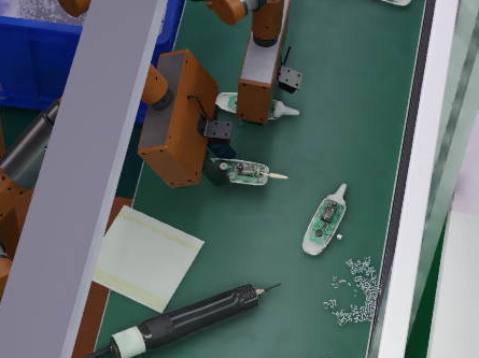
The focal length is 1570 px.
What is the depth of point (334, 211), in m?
2.141
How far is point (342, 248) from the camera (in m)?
2.129
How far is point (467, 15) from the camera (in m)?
1.335
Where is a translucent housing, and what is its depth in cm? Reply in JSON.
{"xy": [226, 166], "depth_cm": 214.5}
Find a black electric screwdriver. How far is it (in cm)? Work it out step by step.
Position in the image: (207, 309)
Endpoints: (190, 304), (200, 329)
Size in the image = √((200 - 190)² + (329 - 304)²) = 27 px
Real size ≈ 3.6 cm
Distance = focal length × real size / size in the image = 1570 × 3.6 / 27 = 209.3 cm
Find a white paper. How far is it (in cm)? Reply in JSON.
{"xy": [150, 248], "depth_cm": 213.3}
